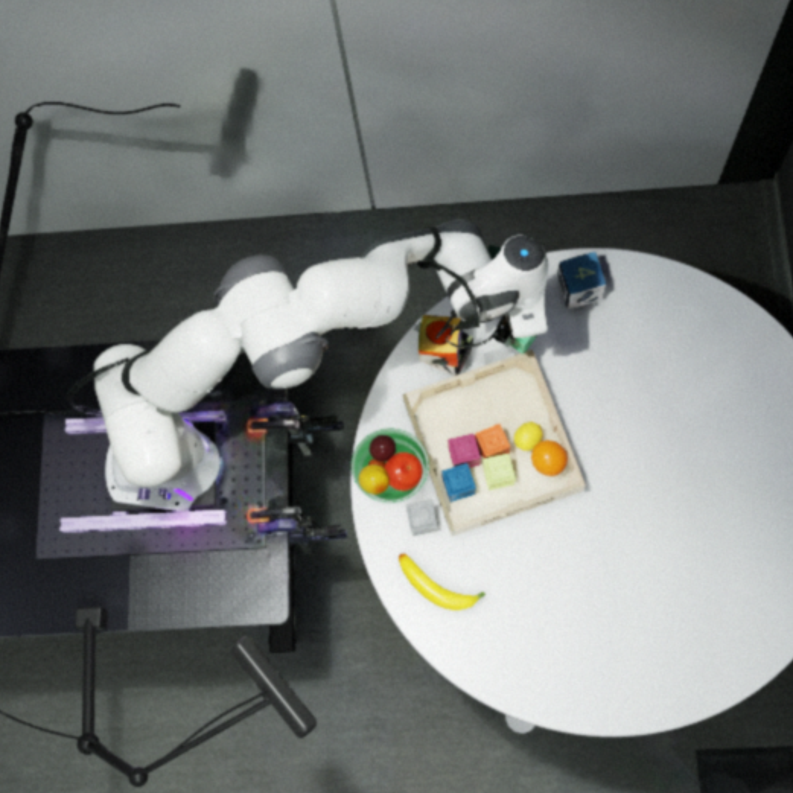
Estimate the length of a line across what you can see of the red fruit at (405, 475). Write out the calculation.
Real size ≈ 7.8 cm
Edges: (399, 452), (410, 490)
Apparent size = sqrt((410 - 399)^2 + (490 - 452)^2) = 40 px
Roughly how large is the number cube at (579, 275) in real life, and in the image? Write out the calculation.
Real size ≈ 10.4 cm
Edges: (575, 257), (587, 304)
Apparent size = sqrt((587 - 575)^2 + (304 - 257)^2) = 49 px
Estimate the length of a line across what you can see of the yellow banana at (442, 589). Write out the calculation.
Real size ≈ 15.7 cm
Edges: (402, 570), (474, 605)
Apparent size = sqrt((474 - 402)^2 + (605 - 570)^2) = 80 px
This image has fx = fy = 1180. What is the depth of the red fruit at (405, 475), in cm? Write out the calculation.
Depth = focal length * real size / apparent size = 1180 * 7.8 / 40 = 230.1 cm
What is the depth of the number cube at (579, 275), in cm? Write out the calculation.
Depth = focal length * real size / apparent size = 1180 * 10.4 / 49 = 250.4 cm
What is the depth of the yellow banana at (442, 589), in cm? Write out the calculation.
Depth = focal length * real size / apparent size = 1180 * 15.7 / 80 = 231.6 cm
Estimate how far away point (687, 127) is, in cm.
302.0
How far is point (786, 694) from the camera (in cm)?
291.2
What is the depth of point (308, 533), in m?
2.336
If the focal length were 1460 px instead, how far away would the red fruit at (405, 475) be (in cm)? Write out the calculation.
Depth = focal length * real size / apparent size = 1460 * 7.8 / 40 = 284.7 cm
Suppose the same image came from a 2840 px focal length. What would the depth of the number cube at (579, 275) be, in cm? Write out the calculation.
Depth = focal length * real size / apparent size = 2840 * 10.4 / 49 = 602.8 cm
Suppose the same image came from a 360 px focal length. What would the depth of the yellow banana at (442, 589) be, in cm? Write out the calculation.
Depth = focal length * real size / apparent size = 360 * 15.7 / 80 = 70.7 cm
